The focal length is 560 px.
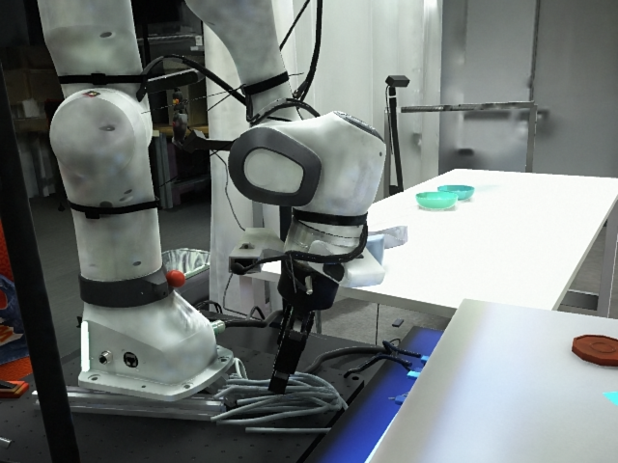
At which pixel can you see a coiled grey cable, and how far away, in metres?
(310,397), 0.748 metres

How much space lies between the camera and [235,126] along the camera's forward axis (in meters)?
1.855

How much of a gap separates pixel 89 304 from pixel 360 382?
402mm

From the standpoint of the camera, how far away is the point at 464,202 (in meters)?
2.086

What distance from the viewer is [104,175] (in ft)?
2.156

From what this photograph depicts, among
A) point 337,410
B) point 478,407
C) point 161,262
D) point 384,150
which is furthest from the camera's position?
point 161,262

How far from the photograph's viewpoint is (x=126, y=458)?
676 millimetres

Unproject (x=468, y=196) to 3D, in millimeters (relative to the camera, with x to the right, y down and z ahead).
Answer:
(595, -131, 2090)

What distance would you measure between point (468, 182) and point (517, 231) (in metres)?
0.820

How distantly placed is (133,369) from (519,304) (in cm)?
76.8

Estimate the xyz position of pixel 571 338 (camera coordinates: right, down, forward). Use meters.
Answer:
(0.315, 0.128, 0.674)

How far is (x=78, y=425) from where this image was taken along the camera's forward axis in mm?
744

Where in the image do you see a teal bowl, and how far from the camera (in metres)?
(428, 197), 2.081 metres

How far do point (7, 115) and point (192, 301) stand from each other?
1774 mm

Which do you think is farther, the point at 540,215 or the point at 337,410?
the point at 540,215

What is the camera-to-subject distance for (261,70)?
2.370ft

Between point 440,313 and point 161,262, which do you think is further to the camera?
point 440,313

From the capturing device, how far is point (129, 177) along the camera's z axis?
691 mm

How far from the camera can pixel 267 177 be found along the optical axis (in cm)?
63.2

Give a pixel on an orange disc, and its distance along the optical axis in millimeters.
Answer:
(603,346), 634 millimeters
